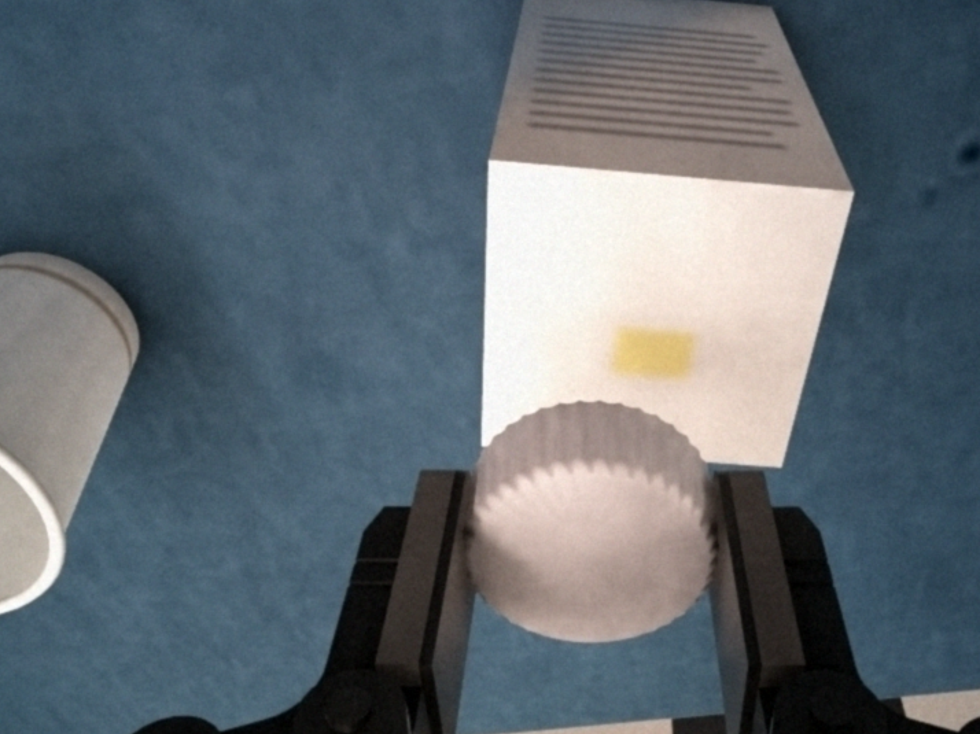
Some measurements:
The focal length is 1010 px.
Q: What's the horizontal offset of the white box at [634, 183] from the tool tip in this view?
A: 7 millimeters right
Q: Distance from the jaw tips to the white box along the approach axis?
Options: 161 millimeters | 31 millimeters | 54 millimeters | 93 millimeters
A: 54 millimeters
